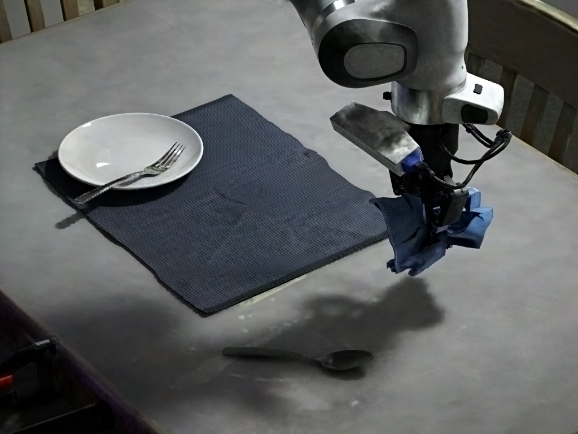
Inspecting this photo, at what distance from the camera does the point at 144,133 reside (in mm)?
3023

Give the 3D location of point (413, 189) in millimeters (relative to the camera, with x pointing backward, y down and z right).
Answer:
(-2637, -34, 150)

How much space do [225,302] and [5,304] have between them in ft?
0.908

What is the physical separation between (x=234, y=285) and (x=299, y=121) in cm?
41.0

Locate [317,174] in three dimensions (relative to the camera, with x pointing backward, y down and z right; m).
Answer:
(-2.949, -0.058, 0.039)

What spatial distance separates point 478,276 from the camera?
274.9 cm

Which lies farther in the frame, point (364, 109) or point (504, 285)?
point (504, 285)

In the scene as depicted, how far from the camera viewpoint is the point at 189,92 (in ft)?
10.307

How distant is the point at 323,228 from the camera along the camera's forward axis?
2.840m

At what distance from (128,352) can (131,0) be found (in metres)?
0.907

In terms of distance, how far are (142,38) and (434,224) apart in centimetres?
81.6

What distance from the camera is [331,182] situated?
293.2 centimetres

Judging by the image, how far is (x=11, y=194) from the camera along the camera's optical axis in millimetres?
2922

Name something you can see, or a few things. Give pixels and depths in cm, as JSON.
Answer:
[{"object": "fork", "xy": [88, 196], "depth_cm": 284.8}, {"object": "blue cloth", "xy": [408, 241], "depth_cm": 261.1}, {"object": "spoon", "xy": [351, 356], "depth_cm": 260.1}]

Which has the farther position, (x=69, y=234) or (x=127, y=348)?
(x=69, y=234)

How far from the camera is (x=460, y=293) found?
2719 mm

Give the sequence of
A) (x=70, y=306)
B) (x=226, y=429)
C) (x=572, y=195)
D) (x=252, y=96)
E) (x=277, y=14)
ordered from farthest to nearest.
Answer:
(x=277, y=14) > (x=252, y=96) > (x=572, y=195) > (x=70, y=306) > (x=226, y=429)

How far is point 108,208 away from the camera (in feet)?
9.469
